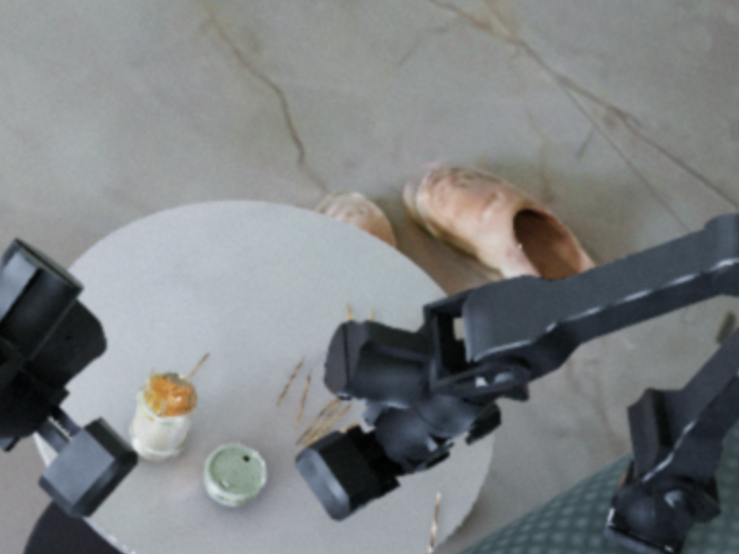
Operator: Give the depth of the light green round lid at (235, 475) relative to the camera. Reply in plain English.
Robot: It's about 1.95 meters away.
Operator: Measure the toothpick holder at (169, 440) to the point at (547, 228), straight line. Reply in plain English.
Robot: Roughly 0.88 meters in a straight line.
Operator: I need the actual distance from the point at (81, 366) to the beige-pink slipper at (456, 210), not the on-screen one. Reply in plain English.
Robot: 1.06 meters or so.
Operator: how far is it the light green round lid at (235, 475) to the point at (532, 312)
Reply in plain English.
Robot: Roughly 0.34 meters in a straight line.
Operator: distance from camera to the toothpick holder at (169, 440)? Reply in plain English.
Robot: Estimated at 1.93 meters.
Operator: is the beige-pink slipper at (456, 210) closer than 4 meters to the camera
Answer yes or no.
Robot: yes
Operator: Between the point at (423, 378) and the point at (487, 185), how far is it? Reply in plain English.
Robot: My estimate is 0.94 meters.
